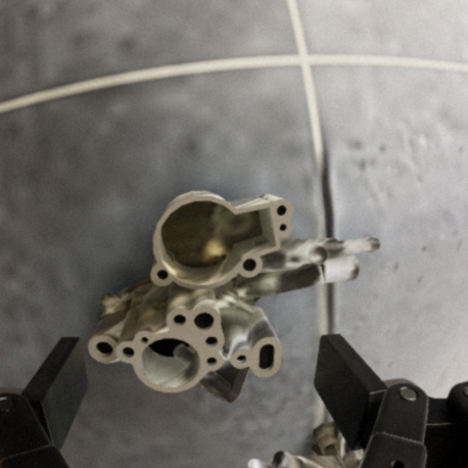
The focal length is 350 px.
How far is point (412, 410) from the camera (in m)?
0.059
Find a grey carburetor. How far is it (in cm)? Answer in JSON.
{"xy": [195, 341], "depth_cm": 12.5}
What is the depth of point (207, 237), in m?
0.161
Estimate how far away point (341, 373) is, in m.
0.091
